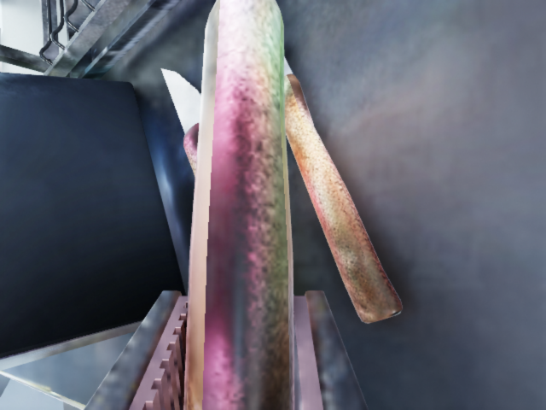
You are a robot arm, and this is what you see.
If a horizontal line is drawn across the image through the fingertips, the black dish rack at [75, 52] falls above it.
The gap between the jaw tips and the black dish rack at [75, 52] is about 10.8 inches.
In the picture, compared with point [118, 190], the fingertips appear lower.
